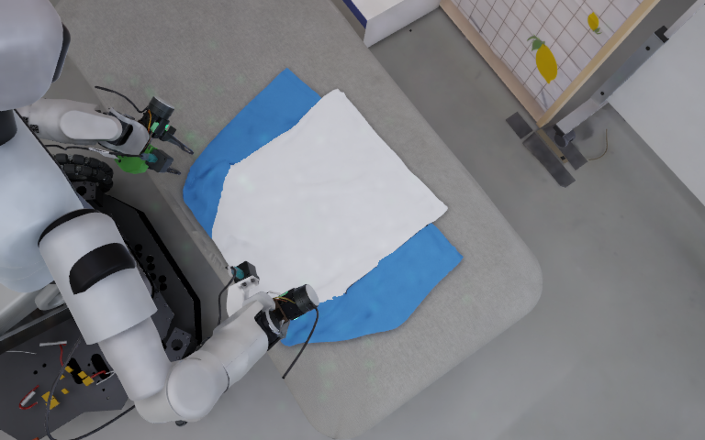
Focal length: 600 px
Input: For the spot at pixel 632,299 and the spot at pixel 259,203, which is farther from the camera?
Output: the spot at pixel 632,299
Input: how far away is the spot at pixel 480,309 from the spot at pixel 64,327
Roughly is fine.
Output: 0.9 m
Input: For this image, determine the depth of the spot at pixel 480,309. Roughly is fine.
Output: 1.2 m
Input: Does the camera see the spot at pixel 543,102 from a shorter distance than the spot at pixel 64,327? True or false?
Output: false
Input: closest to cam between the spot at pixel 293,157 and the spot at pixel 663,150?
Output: the spot at pixel 293,157
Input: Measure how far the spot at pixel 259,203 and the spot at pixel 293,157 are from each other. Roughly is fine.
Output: 0.1 m
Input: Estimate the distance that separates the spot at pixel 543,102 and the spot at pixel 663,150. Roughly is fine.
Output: 0.3 m
